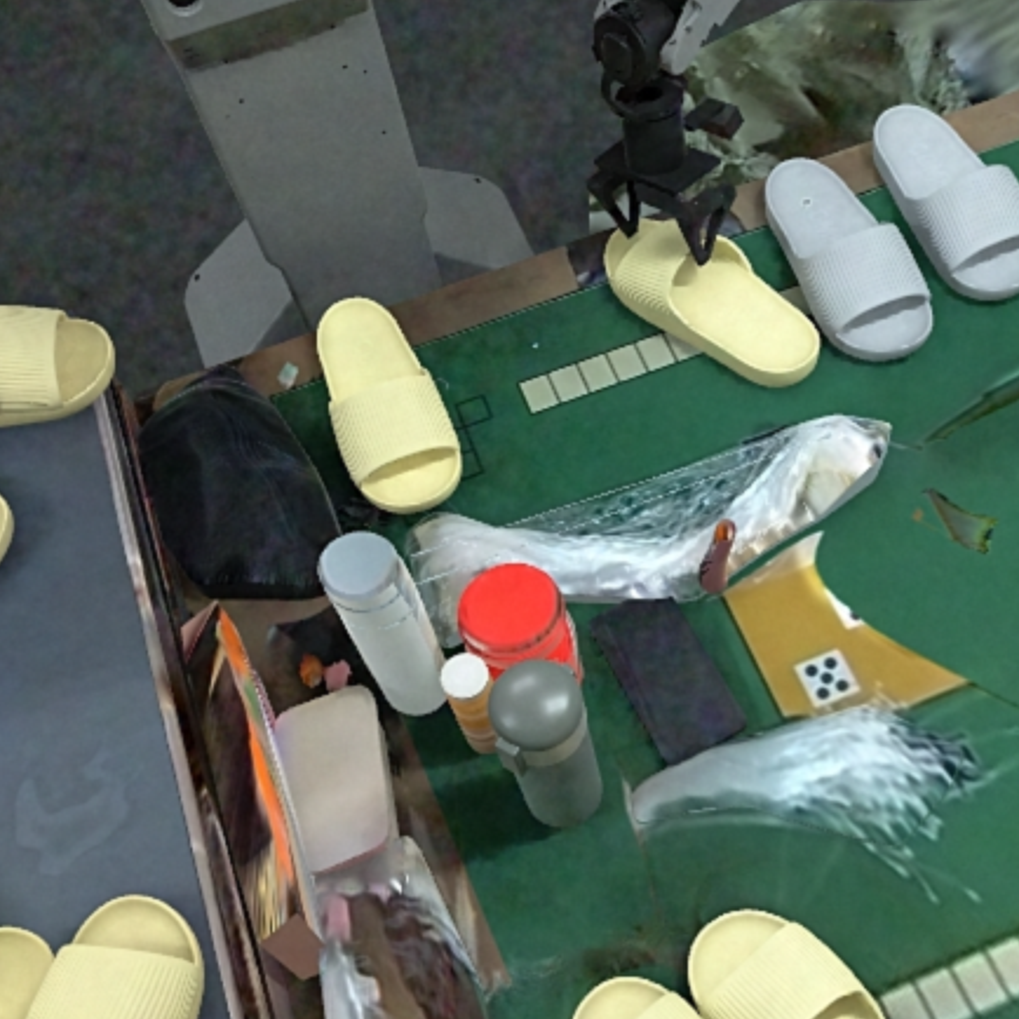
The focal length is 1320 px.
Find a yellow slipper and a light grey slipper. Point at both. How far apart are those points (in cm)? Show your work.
Yellow slipper: pixel (738, 306), depth ≈ 130.8 cm
Light grey slipper: pixel (874, 273), depth ≈ 126.6 cm
Difference across the image ≈ 13.0 cm
Depth difference = 130.8 - 126.6 = 4.2 cm
Straight-line distance = √(difference across the image² + depth difference²) = √(13.0² + 4.2²) = 13.7 cm
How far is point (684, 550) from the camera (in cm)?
119.2
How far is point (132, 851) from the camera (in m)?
0.998
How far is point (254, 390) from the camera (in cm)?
129.8
